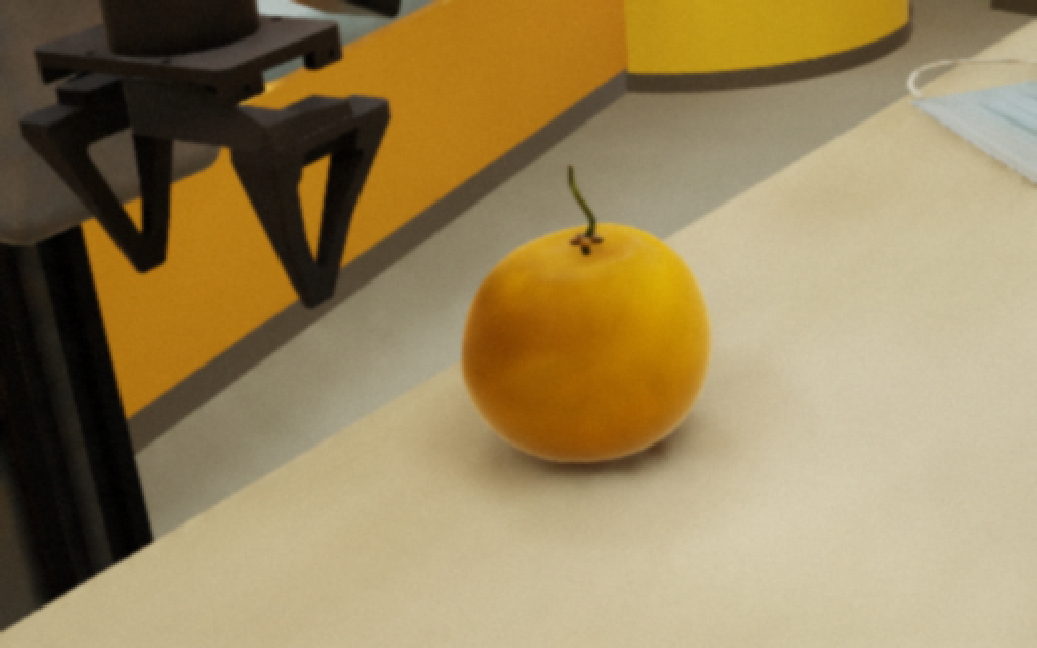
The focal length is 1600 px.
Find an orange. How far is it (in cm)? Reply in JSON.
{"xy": [562, 310], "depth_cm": 45.1}
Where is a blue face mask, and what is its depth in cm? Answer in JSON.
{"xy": [983, 110], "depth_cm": 74.7}
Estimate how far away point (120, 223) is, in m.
0.64
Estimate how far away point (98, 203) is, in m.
0.63
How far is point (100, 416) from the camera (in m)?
1.09
